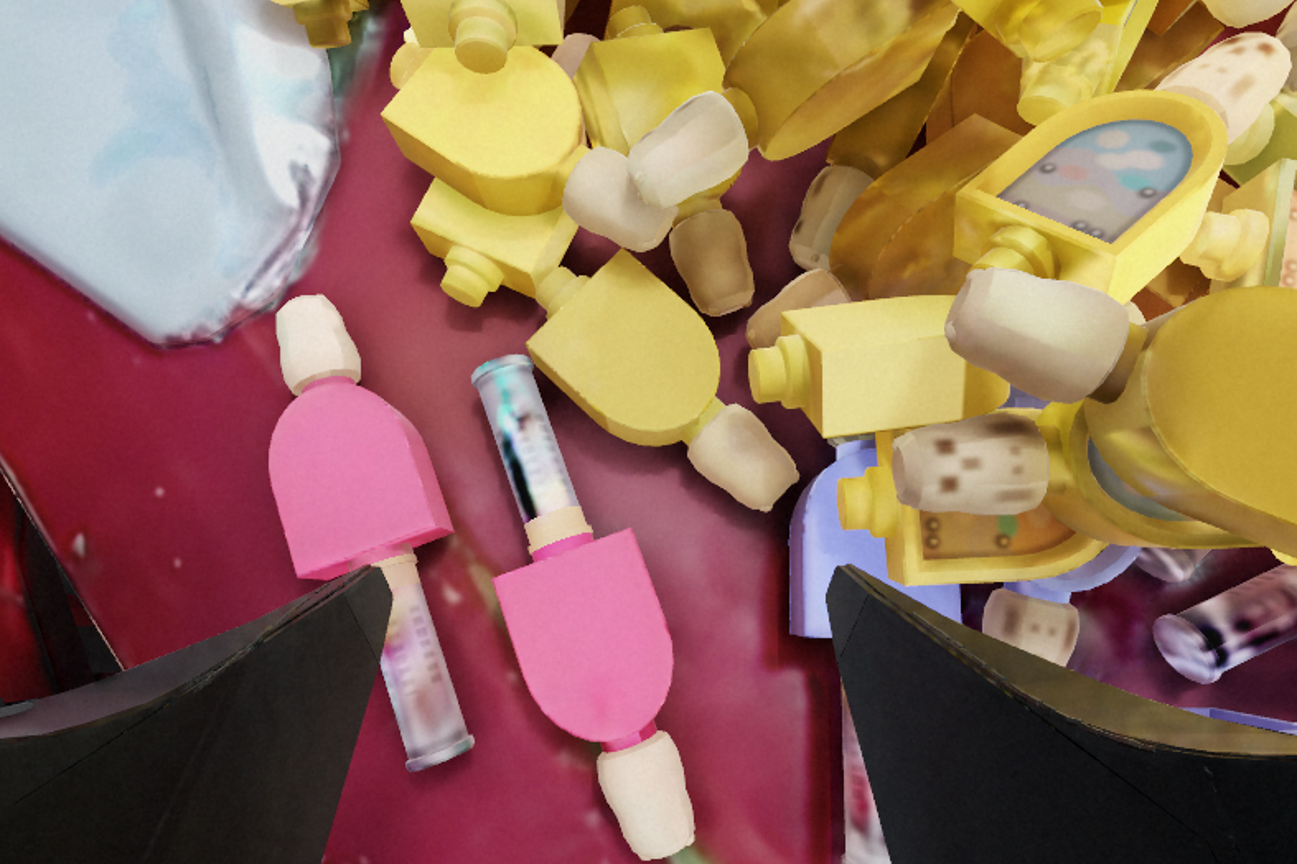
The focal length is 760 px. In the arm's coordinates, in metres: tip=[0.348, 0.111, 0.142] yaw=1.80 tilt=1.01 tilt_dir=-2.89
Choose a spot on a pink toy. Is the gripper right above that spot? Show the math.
Pink toy: at (340, 492)
Where the gripper would land: (625, 576)
Error right in the picture ≈ -0.097 m
Error up in the picture ≈ 0.028 m
Picture right, in the arm's axes = (cos(yaw), sin(yaw)) = (cos(1.80), sin(1.80)) = (-0.227, 0.974)
Picture up, in the arm's axes = (-sin(yaw), cos(yaw)) = (-0.974, -0.227)
Move = error right * picture right + error up * picture up = -0.097 * (-0.227, 0.974) + 0.028 * (-0.974, -0.227) = (-0.005, -0.101) m
Goal = tip + move = (0.348, 0.111) + (-0.005, -0.101) = (0.343, 0.010) m
Distance to move = sqrt((-0.005)^2 + (-0.101)^2) = 0.101 m
Lined up (within 0.02 m)? 0.101 >= 0.02, so no
